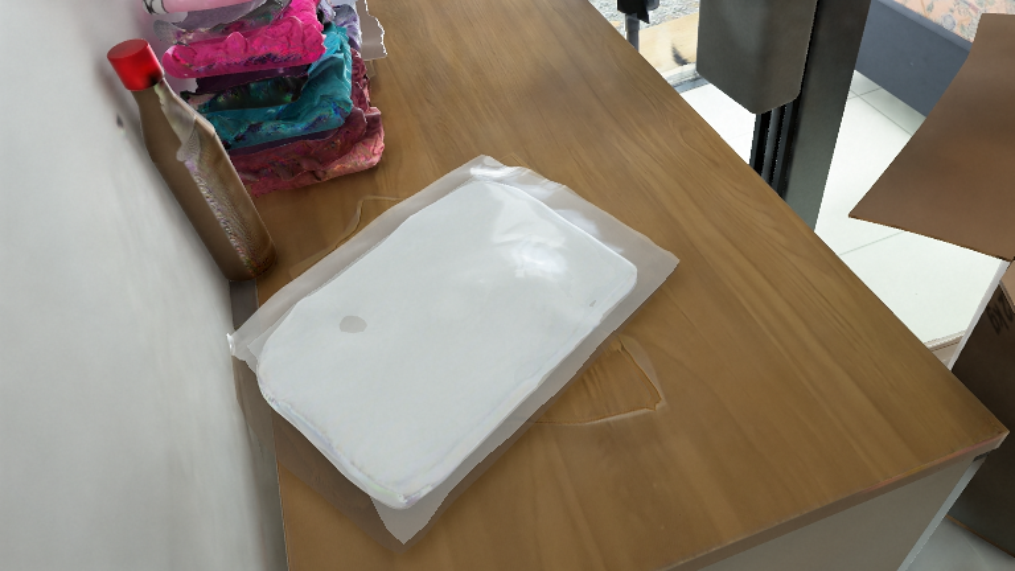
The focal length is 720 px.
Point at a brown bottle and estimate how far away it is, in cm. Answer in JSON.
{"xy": [161, 126], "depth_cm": 55.5}
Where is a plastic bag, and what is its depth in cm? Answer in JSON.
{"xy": [604, 250], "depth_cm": 61.6}
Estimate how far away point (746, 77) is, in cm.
107.3
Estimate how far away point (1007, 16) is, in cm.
75.9
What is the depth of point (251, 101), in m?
0.694
